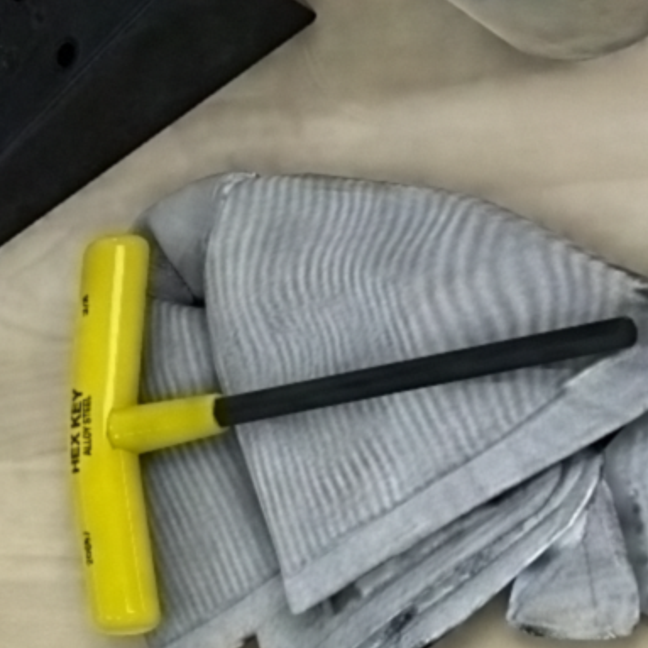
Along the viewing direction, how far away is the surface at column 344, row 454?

41.4 inches

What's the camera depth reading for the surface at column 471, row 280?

41.4 inches

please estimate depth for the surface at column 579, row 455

40.3 inches

